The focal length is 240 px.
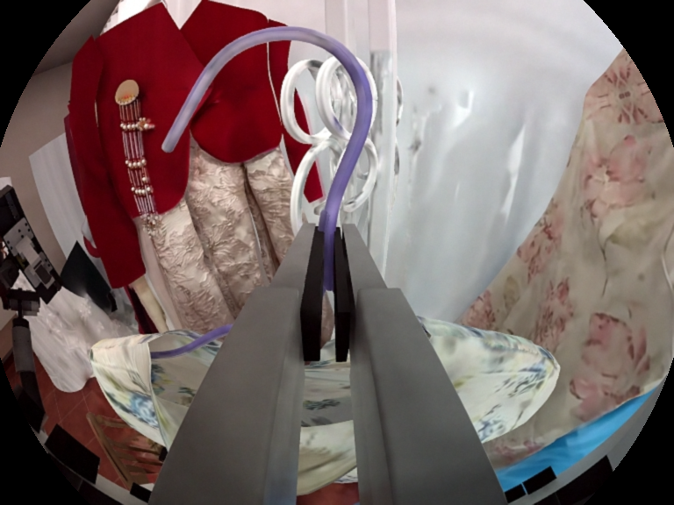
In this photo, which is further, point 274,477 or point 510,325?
point 510,325

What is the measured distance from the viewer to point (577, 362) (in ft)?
0.42

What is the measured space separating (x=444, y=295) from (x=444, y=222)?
9.14 inches

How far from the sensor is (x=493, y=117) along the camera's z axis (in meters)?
0.32

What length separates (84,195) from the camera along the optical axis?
296 millimetres

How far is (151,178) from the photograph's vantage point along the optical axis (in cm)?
34.6

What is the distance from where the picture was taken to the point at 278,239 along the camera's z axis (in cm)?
56.0

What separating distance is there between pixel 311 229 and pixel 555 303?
32.2cm

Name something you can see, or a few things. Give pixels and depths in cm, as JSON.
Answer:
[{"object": "wooden chair", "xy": [156, 446], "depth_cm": 63.9}, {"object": "purple hanger", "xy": [268, 35], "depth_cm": 4.5}]

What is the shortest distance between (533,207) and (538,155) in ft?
0.37

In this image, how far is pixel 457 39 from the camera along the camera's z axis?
272 millimetres

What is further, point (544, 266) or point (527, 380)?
point (544, 266)

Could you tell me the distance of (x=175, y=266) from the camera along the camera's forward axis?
16.44 inches

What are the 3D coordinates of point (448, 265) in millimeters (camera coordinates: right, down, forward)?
(267, 31, 544)

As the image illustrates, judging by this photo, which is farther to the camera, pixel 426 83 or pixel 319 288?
pixel 426 83

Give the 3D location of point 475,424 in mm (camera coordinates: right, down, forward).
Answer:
(100, 125, 125)

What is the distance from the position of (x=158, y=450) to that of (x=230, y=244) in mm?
1102

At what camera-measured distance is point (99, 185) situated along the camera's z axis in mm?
292
